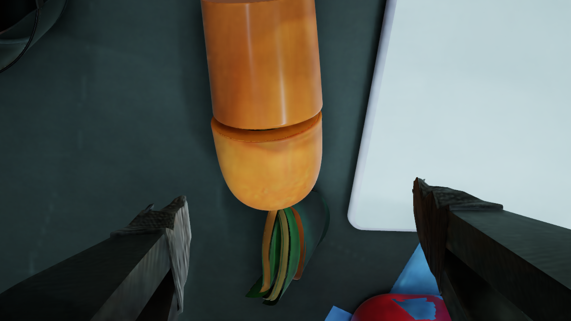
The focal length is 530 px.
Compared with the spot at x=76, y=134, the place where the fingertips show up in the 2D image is lower.
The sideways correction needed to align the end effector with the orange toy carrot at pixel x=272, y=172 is 0.6 centimeters to the left.
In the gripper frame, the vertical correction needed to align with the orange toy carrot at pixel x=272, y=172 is 1.0 centimeters down.
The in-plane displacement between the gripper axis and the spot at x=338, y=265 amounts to 2.7 centimeters to the right and 8.7 centimeters down.
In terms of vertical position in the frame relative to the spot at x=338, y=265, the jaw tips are further up.
